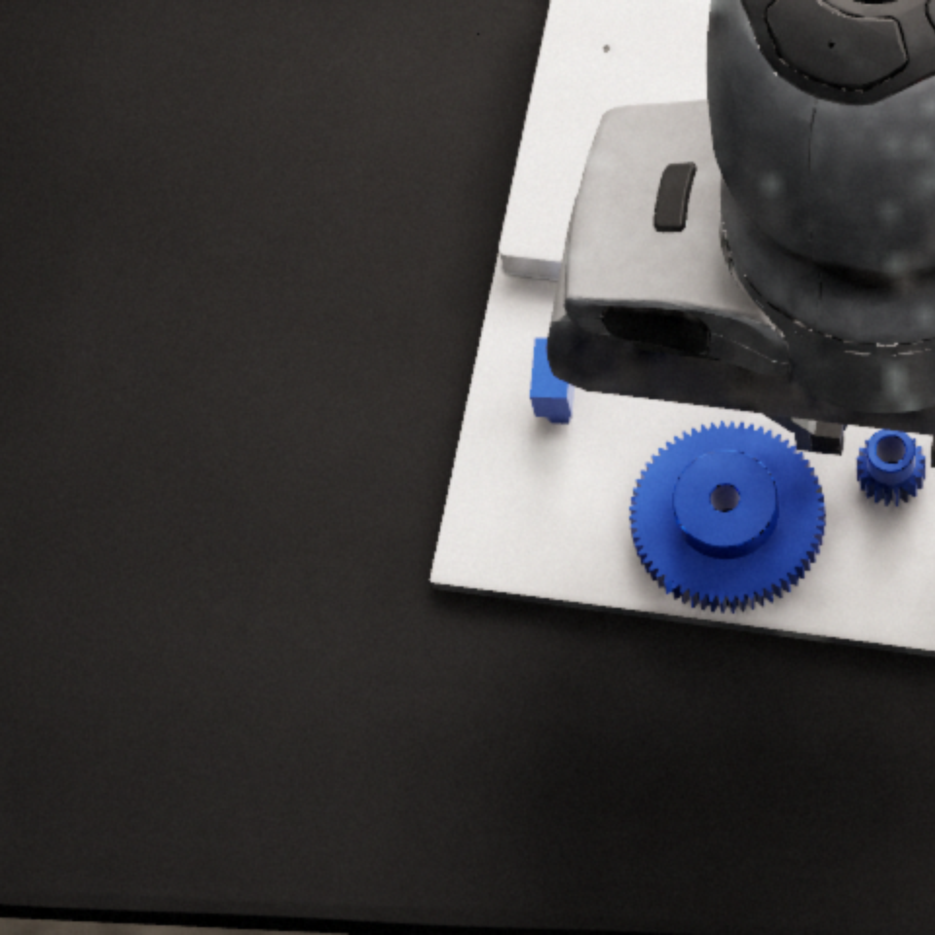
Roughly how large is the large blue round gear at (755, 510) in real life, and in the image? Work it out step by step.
True size ≈ 6.2 cm
Edges: (631, 536), (823, 497)
Size in the image = sqrt((823 - 631)^2 + (536 - 497)^2) = 196 px
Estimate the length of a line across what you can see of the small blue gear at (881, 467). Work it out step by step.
True size ≈ 2.2 cm
Edges: (857, 467), (925, 467)
Size in the image = 925 - 857 = 68 px
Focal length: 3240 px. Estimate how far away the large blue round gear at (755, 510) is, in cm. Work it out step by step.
Distance from the camera = focal length * true size / size in the image = 3240 * 6.2 / 196 = 102.5 cm
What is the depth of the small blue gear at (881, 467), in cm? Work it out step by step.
Distance from the camera = focal length * true size / size in the image = 3240 * 2.2 / 68 = 104.8 cm
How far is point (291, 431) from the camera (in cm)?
107.1
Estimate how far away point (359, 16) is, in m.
1.130
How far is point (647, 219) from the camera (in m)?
0.890
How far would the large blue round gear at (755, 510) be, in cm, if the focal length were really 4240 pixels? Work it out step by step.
Distance from the camera = focal length * true size / size in the image = 4240 * 6.2 / 196 = 134.1 cm
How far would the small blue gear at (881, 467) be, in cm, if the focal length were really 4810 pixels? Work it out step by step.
Distance from the camera = focal length * true size / size in the image = 4810 * 2.2 / 68 = 155.6 cm
